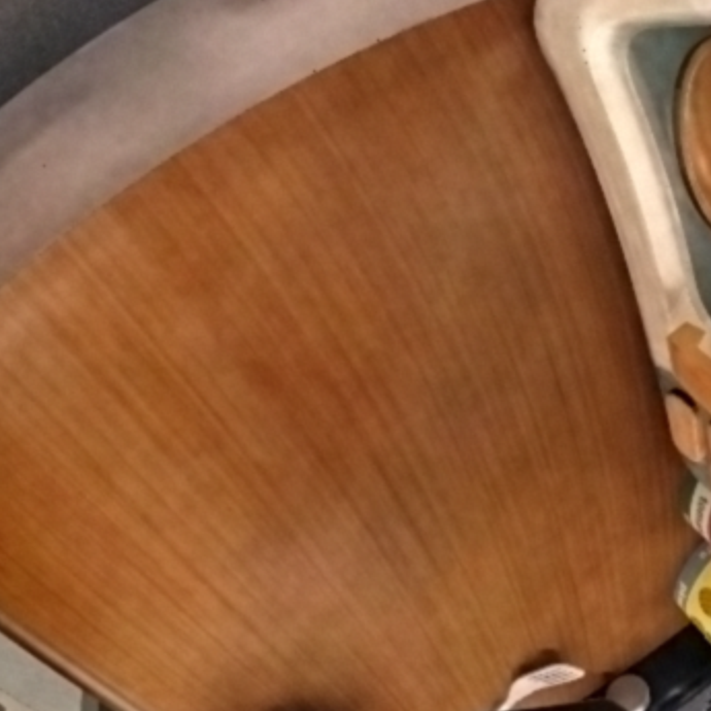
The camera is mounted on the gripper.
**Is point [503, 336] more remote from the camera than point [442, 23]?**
yes

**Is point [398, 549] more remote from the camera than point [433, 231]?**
yes

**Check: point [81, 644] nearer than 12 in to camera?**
yes

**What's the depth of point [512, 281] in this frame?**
8.0 in

